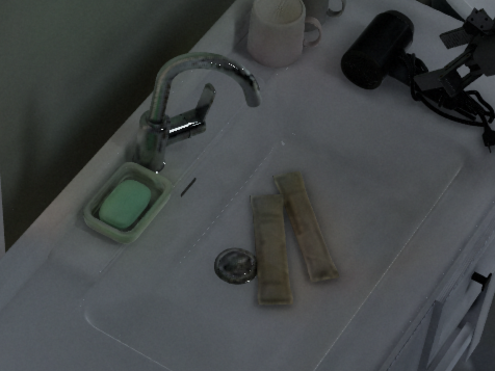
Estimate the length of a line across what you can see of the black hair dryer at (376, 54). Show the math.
Real size: about 12.1 cm
Edge pixels: (373, 89), (380, 13)
Apparent size = sqrt((380 - 373)^2 + (89 - 13)^2) = 76 px
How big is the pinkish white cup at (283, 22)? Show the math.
Real size: about 11.5 cm
Edge pixels: (248, 52), (304, 6)
Apparent size = sqrt((304 - 248)^2 + (52 - 6)^2) = 72 px
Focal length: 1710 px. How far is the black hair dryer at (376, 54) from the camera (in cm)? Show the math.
Depth = focal length * real size / apparent size = 1710 * 12.1 / 76 = 272.2 cm
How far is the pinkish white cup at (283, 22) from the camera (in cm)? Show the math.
Depth = focal length * real size / apparent size = 1710 * 11.5 / 72 = 273.1 cm
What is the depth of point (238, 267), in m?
2.546
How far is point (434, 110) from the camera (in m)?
2.572
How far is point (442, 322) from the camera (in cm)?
262.4
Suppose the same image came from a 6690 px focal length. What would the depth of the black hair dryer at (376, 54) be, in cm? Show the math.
Depth = focal length * real size / apparent size = 6690 * 12.1 / 76 = 1065.1 cm
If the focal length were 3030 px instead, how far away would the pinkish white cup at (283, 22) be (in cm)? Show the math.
Depth = focal length * real size / apparent size = 3030 * 11.5 / 72 = 484.0 cm
